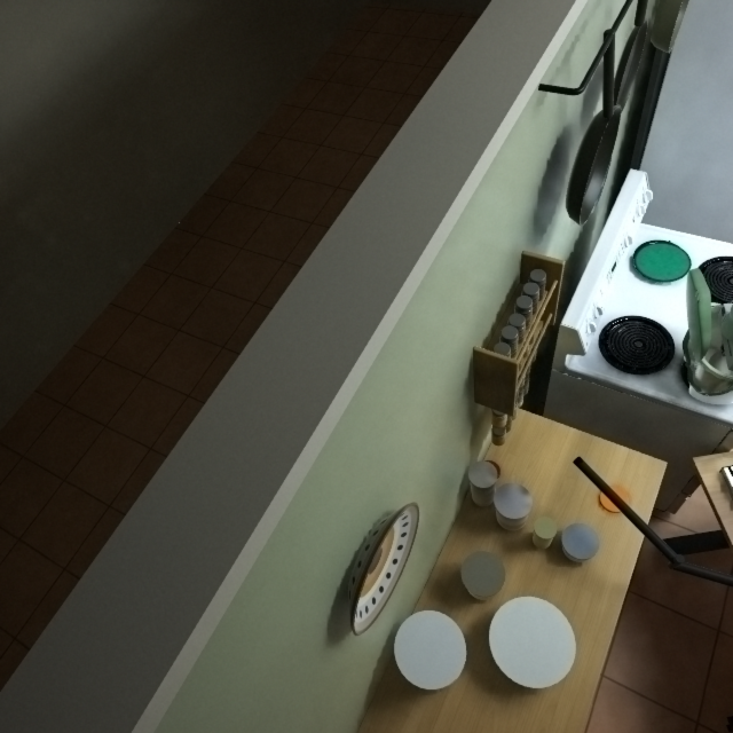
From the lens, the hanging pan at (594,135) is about 130 centimetres away.
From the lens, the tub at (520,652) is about 157 centimetres away.
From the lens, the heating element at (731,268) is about 218 centimetres away.
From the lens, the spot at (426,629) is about 154 centimetres away.
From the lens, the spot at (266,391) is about 74 centimetres away.
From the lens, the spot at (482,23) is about 108 centimetres away.
